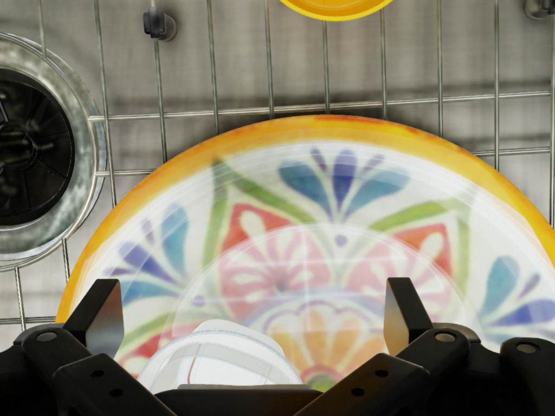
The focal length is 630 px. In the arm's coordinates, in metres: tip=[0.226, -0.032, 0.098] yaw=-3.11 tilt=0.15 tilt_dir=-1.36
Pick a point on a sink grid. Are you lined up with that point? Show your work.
Sink grid: pixel (160, 25)
Where the gripper would land: (266, 239)
Offset right in the image: about -0.050 m
Offset up in the image: about 0.101 m
Image right, in the arm's axes = (cos(yaw), sin(yaw)) = (cos(-3.11), sin(-3.11)) = (-1.000, -0.032)
Image up, in the arm's axes = (-sin(yaw), cos(yaw)) = (0.032, -1.000)
Move = offset right * image right + offset up * image up = -0.050 * (-1.000, -0.032) + 0.101 * (0.032, -1.000) = (0.053, -0.099) m
Goal = tip + move = (0.226, -0.032) + (0.053, -0.099) = (0.279, -0.131) m
Length of the move = sqrt(0.053^2 + (-0.099)^2) = 0.112 m
Lined up (within 0.02 m)? 0.112 >= 0.02, so no
